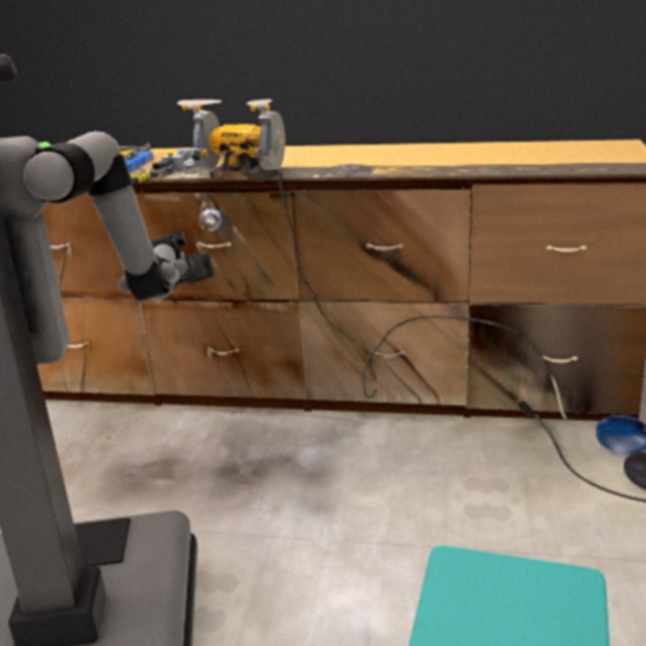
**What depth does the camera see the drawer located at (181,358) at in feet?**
8.4

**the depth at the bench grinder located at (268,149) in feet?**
7.2

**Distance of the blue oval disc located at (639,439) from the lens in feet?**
7.4

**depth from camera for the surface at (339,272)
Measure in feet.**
7.6

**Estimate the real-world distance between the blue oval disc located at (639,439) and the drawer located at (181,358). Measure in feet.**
4.8

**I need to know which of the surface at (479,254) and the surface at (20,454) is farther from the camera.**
surface at (479,254)

